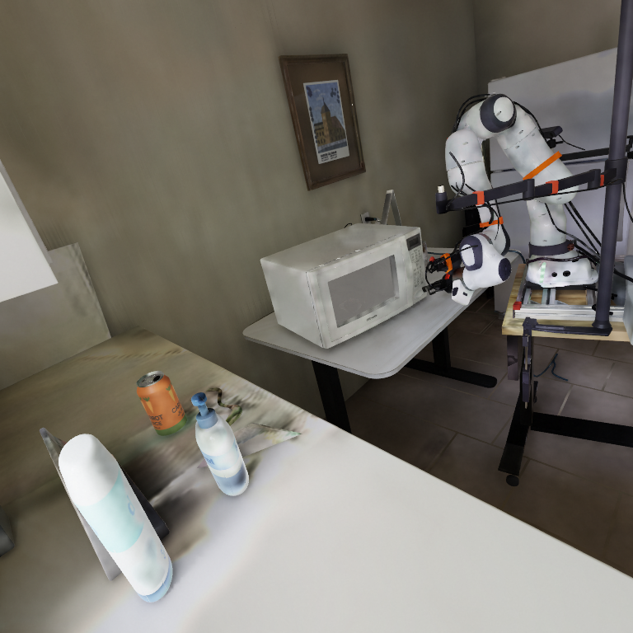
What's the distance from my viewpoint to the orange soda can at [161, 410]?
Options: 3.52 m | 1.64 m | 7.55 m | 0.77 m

0.77 m

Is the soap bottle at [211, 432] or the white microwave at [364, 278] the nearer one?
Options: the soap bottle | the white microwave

the soap bottle

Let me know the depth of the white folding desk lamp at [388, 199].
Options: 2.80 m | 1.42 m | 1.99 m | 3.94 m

1.99 m

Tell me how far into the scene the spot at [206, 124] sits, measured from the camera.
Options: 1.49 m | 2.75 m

1.49 m

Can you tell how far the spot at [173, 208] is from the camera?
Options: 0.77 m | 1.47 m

1.47 m

